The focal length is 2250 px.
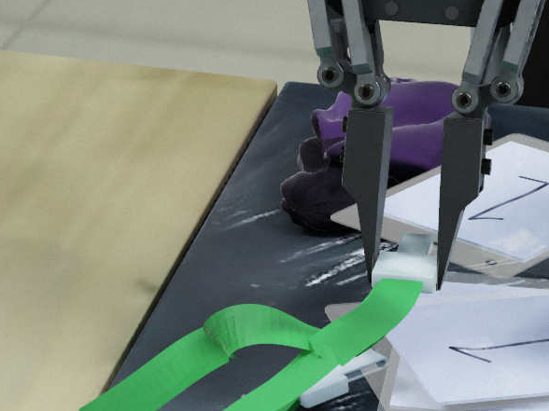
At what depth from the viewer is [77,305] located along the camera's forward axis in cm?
89.8

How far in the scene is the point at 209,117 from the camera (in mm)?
1043

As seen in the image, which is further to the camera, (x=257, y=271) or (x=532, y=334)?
(x=257, y=271)

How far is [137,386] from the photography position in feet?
2.41

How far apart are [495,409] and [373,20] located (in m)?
0.16

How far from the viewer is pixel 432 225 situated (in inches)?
31.19

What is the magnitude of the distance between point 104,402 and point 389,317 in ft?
0.32

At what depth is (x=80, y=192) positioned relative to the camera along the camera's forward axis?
3.216 feet

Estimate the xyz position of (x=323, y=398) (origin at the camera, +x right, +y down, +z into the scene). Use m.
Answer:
(0.018, 0.070, 0.814)

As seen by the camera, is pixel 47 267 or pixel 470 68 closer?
pixel 470 68

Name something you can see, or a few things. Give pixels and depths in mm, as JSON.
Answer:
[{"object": "white badge", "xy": [419, 358], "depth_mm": 837}]

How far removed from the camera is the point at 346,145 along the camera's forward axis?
74.6 cm

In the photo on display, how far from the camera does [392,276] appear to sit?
2.451 ft

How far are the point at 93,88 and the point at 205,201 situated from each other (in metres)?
0.13

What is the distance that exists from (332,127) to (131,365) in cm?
15.4

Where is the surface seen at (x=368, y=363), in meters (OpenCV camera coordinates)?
(0.035, 0.058, 0.828)

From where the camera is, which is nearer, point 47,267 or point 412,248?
point 412,248

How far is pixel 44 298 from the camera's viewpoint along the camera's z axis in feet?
2.96
